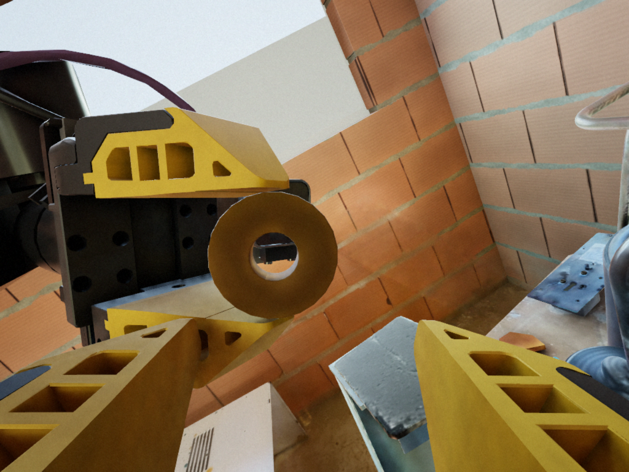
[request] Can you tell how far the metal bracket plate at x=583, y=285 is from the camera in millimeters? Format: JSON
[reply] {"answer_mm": 448}
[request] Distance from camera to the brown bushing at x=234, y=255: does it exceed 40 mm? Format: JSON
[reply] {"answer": true}
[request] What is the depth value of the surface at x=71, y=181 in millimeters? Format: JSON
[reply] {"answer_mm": 103}
